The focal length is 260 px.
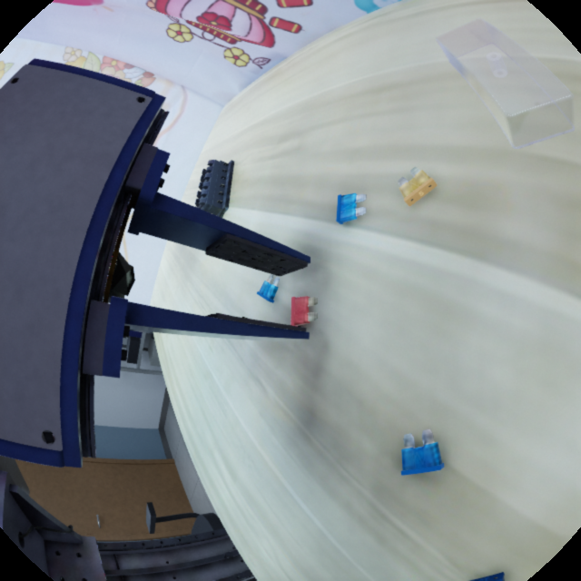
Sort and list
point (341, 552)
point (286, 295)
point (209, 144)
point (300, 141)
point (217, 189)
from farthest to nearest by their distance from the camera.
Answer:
point (209, 144), point (217, 189), point (300, 141), point (286, 295), point (341, 552)

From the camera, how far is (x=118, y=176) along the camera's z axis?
0.237 feet

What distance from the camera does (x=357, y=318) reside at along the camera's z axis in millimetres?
131

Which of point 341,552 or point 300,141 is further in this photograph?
point 300,141

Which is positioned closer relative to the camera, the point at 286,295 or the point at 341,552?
the point at 341,552

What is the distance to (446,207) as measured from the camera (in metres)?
0.102

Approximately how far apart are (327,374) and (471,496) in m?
0.099

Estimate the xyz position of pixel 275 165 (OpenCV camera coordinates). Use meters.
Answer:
(-0.015, -0.125, 0.237)

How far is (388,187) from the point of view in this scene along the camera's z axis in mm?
130

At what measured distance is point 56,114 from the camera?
5.4 centimetres

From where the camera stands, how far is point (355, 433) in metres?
0.115

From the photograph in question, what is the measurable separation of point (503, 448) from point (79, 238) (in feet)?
0.545

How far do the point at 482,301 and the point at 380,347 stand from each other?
5.2cm

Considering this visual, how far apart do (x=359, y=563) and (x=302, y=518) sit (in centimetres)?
4.9

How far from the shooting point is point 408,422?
95mm

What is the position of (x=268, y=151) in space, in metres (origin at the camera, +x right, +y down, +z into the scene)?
(-0.025, -0.156, 0.259)

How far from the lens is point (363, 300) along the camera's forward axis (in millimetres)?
130

